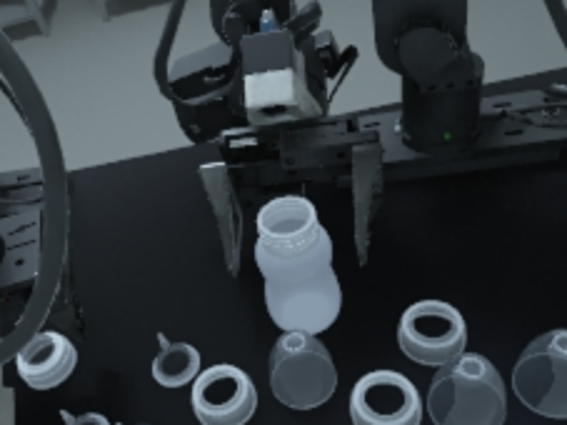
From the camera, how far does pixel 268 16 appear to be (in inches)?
14.70

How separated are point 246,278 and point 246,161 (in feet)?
0.31

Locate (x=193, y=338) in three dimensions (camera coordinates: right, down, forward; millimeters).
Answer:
(-70, 97, 429)

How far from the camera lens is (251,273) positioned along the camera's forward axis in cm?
46.8

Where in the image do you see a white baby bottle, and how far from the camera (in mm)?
(283, 223), 402 mm

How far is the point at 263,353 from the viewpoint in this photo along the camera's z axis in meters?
0.41

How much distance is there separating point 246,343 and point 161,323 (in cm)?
7.4

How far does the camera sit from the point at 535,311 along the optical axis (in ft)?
1.33

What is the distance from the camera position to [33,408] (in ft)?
1.32

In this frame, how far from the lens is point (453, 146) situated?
494mm

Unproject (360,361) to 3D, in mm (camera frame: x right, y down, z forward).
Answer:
(52, 103, 395)

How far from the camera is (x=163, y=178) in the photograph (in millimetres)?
578

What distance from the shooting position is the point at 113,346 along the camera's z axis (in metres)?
0.43
